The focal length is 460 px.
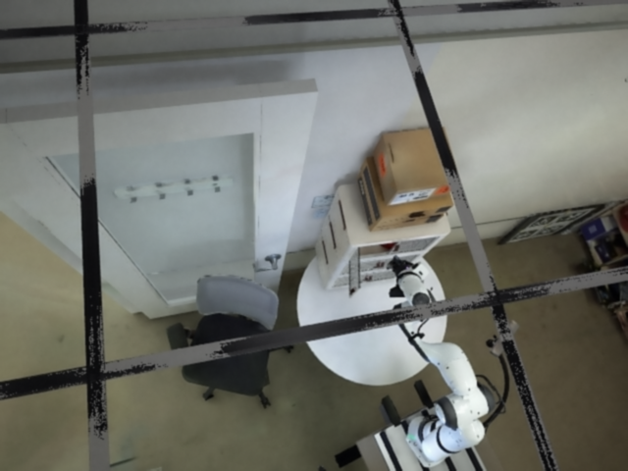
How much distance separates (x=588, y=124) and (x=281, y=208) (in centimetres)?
143.7

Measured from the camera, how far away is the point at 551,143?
2178 millimetres

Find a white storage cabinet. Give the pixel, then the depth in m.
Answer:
(370, 263), 2.351 m

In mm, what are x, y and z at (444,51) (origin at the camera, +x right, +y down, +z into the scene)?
(395, -559, 1385)

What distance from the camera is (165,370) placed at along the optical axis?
3.14m

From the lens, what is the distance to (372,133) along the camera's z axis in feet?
5.76

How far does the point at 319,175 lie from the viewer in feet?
6.54

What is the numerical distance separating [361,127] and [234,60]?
1.982ft

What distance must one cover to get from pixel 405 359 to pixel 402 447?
0.54 meters

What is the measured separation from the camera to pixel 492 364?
343.4cm

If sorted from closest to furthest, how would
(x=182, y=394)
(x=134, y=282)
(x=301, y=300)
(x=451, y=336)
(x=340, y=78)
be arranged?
1. (x=340, y=78)
2. (x=134, y=282)
3. (x=301, y=300)
4. (x=182, y=394)
5. (x=451, y=336)

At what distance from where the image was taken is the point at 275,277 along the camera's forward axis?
290.3cm

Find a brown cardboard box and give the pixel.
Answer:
[392, 214]

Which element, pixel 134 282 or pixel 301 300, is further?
pixel 301 300

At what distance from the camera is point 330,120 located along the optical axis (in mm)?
1610

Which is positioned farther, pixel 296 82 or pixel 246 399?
pixel 246 399

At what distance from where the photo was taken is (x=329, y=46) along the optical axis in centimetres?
126.1

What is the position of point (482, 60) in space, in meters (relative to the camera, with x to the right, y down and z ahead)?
(0.540, -0.562, 1.464)

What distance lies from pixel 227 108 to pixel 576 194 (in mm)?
2681
